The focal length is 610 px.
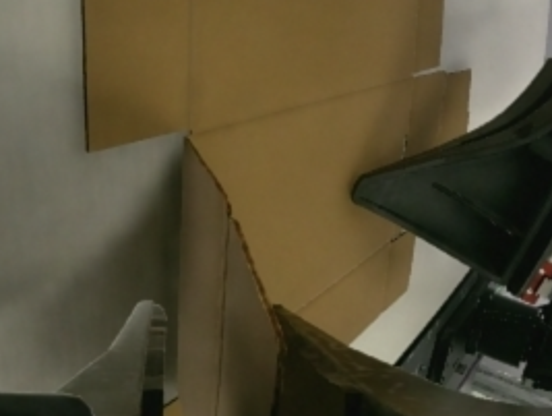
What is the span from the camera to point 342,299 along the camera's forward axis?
0.996 feet

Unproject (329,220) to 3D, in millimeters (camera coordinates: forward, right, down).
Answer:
(267, 24, 5)

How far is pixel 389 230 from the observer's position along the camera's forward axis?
1.109 feet

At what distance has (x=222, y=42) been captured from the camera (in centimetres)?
17.4

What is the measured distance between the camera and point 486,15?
0.423 m

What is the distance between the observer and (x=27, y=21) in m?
0.120

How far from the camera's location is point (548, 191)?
0.246m

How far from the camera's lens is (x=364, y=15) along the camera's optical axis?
0.817 feet

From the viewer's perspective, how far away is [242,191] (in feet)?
0.667

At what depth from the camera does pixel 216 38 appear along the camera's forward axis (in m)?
0.171
